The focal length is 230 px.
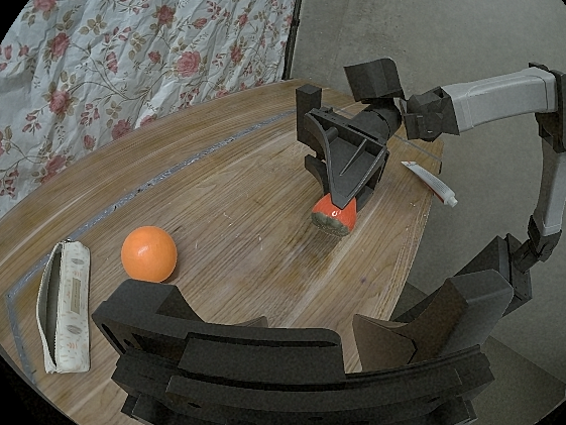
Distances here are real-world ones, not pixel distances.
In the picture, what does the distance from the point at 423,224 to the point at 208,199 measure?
0.416 meters

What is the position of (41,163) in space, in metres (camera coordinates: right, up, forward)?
(-0.579, 0.110, 0.330)

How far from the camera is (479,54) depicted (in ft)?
1.513

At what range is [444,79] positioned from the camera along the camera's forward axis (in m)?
0.612

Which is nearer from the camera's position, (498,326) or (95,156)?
(95,156)

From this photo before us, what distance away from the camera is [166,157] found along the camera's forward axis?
1.512ft

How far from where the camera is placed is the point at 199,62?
0.578 m

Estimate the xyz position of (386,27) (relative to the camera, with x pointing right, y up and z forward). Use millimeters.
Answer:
(393, 716, 631)

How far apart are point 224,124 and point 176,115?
17.4 cm

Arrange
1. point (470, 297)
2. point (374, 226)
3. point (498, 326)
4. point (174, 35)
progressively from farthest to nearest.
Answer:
point (498, 326), point (174, 35), point (374, 226), point (470, 297)

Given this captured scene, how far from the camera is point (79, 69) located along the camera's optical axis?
0.301 meters

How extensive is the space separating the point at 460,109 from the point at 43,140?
0.774m

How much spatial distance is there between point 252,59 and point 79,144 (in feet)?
2.184

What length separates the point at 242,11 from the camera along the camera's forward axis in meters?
0.563

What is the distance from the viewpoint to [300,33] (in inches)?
34.12

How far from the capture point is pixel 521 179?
0.566m

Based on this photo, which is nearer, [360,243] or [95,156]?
[360,243]
